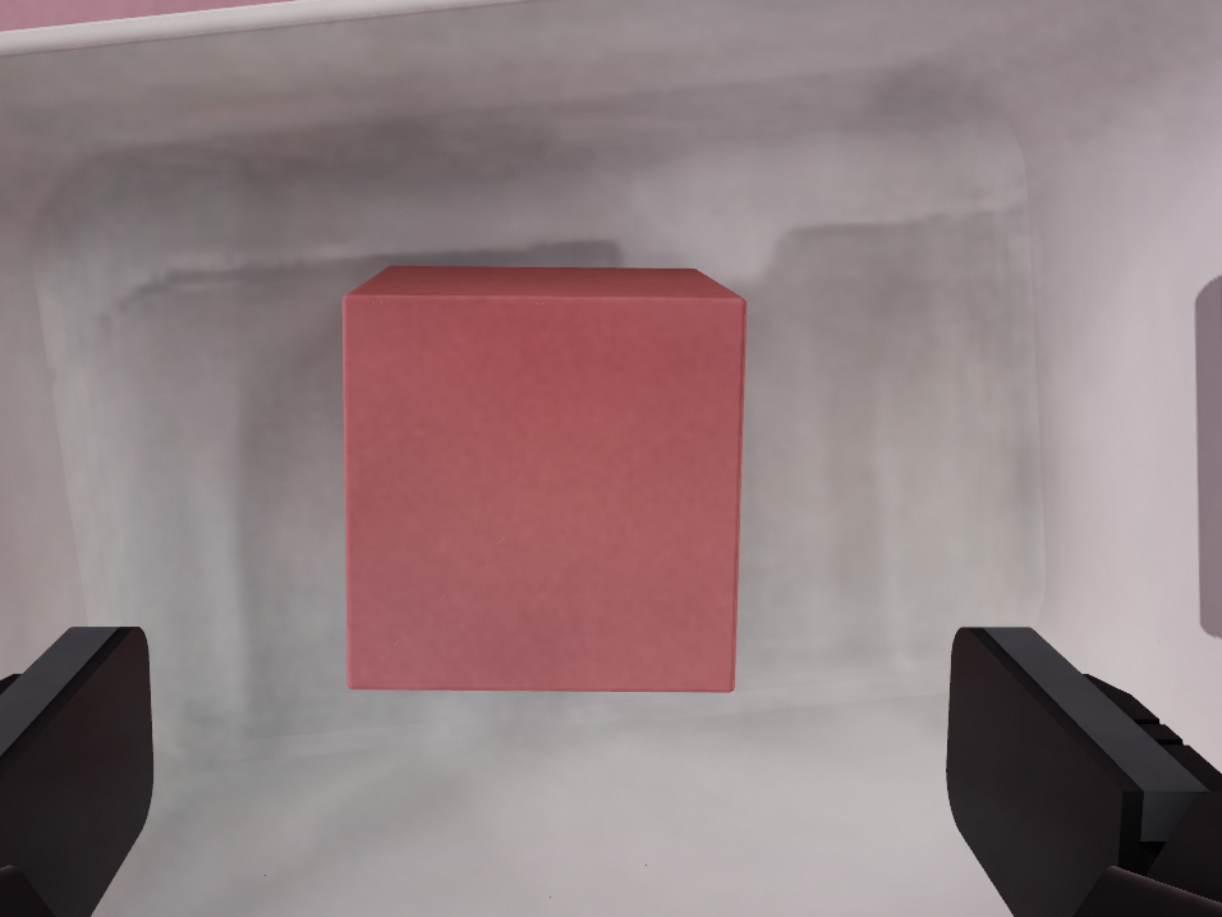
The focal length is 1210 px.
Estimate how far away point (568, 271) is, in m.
0.266
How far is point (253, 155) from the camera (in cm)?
27.3
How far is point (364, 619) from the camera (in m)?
0.221
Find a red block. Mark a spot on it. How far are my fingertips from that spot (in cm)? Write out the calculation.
Where the fingertips would meet: at (549, 689), depth: about 13.6 cm
Red block: at (517, 408), depth: about 21.6 cm
Ahead = object depth - fingertip depth = 21.6 - 13.6 = 8.0 cm
Right of the fingertips: about -0.5 cm
Down from the fingertips: about -2.6 cm
Straight-line distance = sqrt(ahead^2 + right^2 + down^2) = sqrt(8.0^2 + (-0.5)^2 + (-2.6)^2) = 8.4 cm
